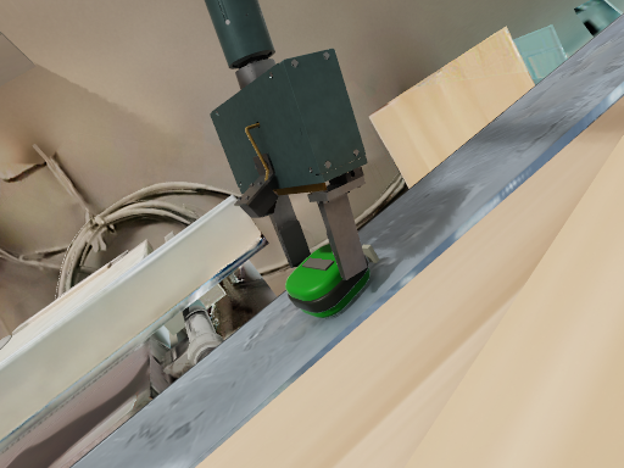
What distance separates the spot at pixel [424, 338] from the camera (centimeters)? approximately 24.5 centimeters
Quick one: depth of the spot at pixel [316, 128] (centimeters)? approximately 26.4 centimeters
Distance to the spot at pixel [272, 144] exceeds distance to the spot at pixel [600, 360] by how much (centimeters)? approximately 14.3 centimeters
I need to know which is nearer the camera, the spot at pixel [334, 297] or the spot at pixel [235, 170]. the spot at pixel [334, 297]
